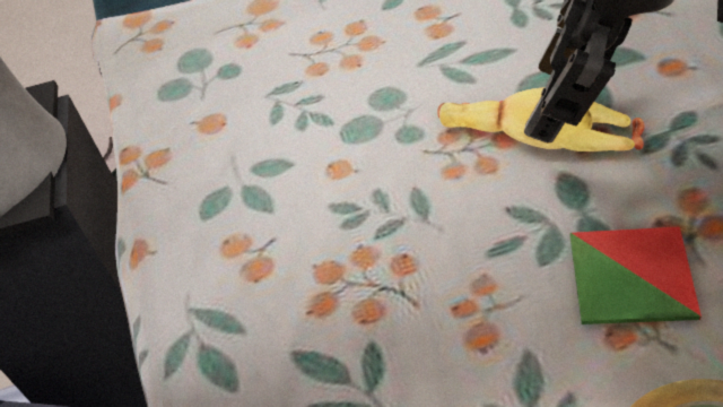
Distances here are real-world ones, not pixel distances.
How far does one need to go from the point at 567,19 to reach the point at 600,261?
0.156 m

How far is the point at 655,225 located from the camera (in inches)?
22.77

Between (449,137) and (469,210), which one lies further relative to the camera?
(449,137)

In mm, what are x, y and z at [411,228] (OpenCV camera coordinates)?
(35, 18, 610)

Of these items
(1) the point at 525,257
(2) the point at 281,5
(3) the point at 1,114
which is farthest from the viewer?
(2) the point at 281,5

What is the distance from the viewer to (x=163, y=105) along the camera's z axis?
0.743 m

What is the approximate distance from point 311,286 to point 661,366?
229 mm

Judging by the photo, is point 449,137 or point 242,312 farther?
point 449,137

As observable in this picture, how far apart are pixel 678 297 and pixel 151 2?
22.55 inches

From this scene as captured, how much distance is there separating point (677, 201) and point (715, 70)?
0.457ft

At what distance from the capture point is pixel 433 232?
0.605m

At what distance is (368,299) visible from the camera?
0.576 meters

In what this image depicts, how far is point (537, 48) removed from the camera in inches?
28.17

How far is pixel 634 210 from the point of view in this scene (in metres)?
0.589

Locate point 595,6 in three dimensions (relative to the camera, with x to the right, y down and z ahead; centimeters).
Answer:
(14.0, -11.7, 51.6)

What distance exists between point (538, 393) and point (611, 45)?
0.705 ft

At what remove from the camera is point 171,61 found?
2.567ft

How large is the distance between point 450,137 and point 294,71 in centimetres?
16.3

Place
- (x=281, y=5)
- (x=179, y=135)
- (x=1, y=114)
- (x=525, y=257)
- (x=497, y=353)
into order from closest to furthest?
(x=497, y=353), (x=525, y=257), (x=1, y=114), (x=179, y=135), (x=281, y=5)

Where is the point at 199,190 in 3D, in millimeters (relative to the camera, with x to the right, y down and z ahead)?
(-125, -10, 668)

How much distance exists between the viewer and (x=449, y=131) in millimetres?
668

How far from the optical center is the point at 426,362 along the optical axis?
53.8cm

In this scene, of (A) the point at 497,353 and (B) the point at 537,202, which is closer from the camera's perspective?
(A) the point at 497,353
